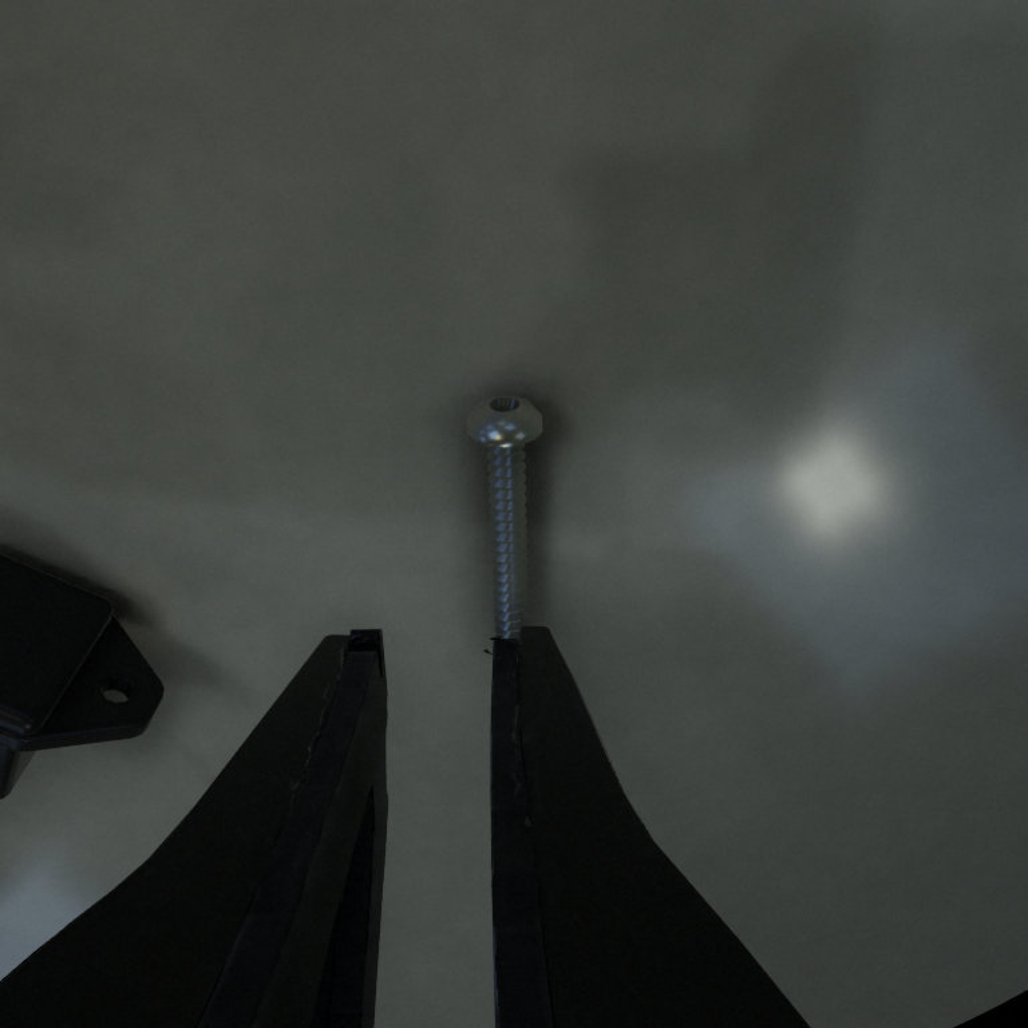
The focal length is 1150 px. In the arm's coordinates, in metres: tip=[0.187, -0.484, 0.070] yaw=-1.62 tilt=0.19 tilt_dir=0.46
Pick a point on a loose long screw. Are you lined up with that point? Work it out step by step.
Loose long screw: pixel (490, 418)
Going straight down, the gripper lands at: (476, 530)
Error right in the picture ≈ 0.002 m
Error up in the picture ≈ 0.017 m
Picture right, in the arm's axes = (cos(yaw), sin(yaw)) = (cos(-1.62), sin(-1.62)) = (-0.049, -0.999)
Picture up, in the arm's axes = (-sin(yaw), cos(yaw)) = (0.999, -0.049)
Move = error right · picture right + error up · picture up = 0.002 · (-0.049, -0.999) + 0.017 · (0.999, -0.049) = (0.017, -0.003) m
Target = tip + move = (0.187, -0.484) + (0.017, -0.003) = (0.204, -0.487) m
Distance to move = √(0.017² + (-0.003)²) = 0.017 m
Lined up (within 0.02 m)? 0.017 < 0.02, so yes
